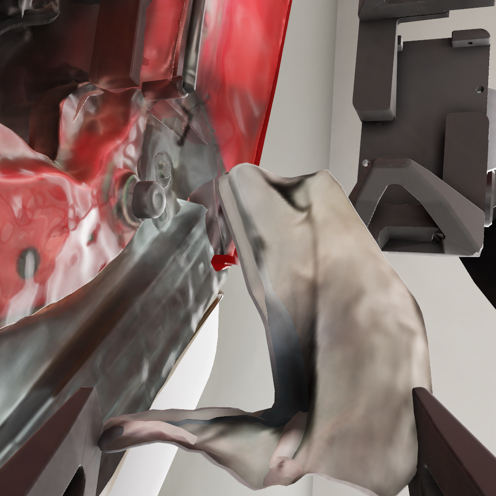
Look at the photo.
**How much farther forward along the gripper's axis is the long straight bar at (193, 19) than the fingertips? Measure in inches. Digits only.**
11.4

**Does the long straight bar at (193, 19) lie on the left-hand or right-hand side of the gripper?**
left

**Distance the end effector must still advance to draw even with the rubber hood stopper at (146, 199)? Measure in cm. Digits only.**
19.7

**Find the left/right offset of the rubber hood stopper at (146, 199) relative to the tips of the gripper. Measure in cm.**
left: 5.6

